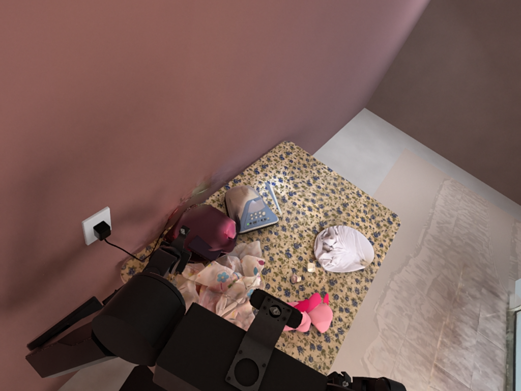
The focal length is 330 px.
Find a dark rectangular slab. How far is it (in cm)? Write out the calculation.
Position in the image: (200, 245)
Opposite edges: (192, 240), (218, 256)
Span in the image = √((218 - 192)² + (256 - 240)²) = 31 px
True span ≈ 11.2 cm
Distance from the camera = focal length × true span / span in the image = 330 × 11.2 / 31 = 119.2 cm
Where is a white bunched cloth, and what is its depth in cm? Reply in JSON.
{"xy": [329, 249], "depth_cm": 145.8}
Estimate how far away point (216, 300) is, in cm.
115.2
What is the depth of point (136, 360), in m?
0.56
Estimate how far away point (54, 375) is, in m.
0.75
